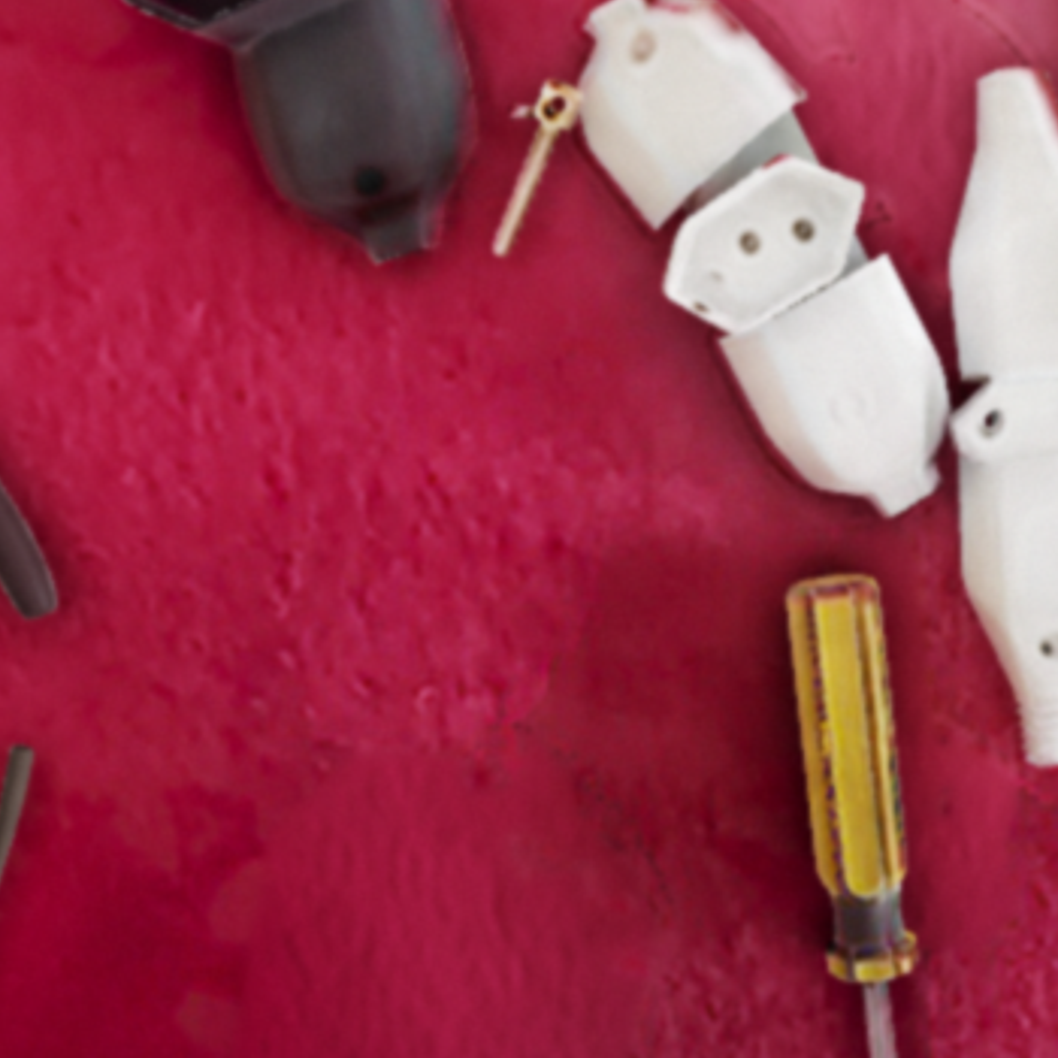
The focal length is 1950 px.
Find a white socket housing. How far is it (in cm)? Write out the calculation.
Position in the image: (772, 201)
Edge pixels: (680, 301), (864, 189)
Size in the image = √((864 - 680)² + (301 - 189)²) = 215 px
Real size ≈ 3.6 cm
Distance from the camera = focal length · real size / size in the image = 1950 · 3.6 / 215 = 32.7 cm
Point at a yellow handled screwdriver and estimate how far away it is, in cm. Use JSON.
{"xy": [832, 693], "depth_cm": 35.7}
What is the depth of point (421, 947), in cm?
38.5
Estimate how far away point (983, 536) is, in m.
0.363
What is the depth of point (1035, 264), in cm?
35.0
